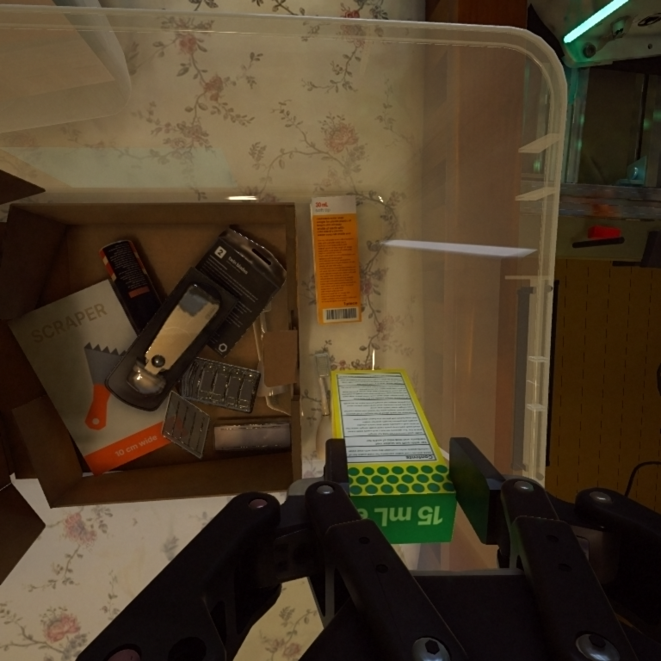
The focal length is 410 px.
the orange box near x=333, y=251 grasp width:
49 mm
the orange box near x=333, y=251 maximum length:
135 mm
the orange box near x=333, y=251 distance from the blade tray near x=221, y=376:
186 mm
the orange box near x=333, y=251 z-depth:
441 mm
